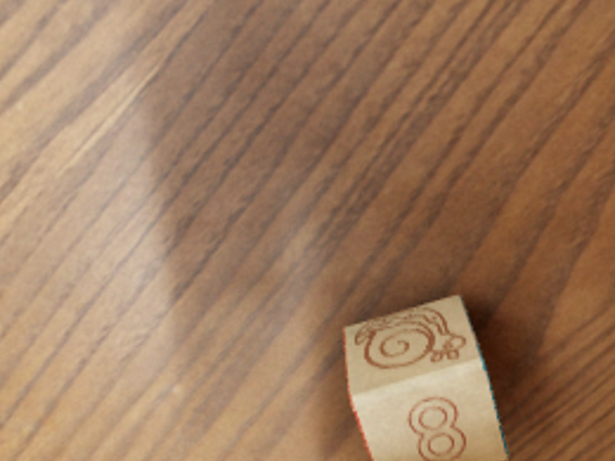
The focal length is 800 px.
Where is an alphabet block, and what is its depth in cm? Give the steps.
Pixel: (405, 403)
Edges: (355, 414), (486, 375)
Size in the image = √((486 − 355)² + (414 − 375)²) = 137 px
Real size ≈ 3.0 cm
Depth = focal length × real size ÷ size in the image = 800 × 3.0 ÷ 137 = 17.5 cm
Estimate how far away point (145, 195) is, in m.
0.176
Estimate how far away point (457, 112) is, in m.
0.178
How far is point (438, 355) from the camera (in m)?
0.176
